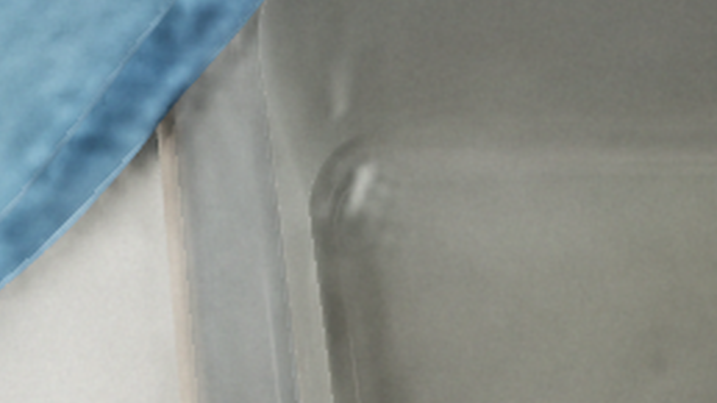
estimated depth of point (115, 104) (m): 0.209
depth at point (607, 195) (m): 0.306
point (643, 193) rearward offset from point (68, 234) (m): 0.099
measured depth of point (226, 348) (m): 0.201
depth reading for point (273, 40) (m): 0.241
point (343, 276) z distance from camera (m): 0.288
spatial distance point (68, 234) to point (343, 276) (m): 0.085
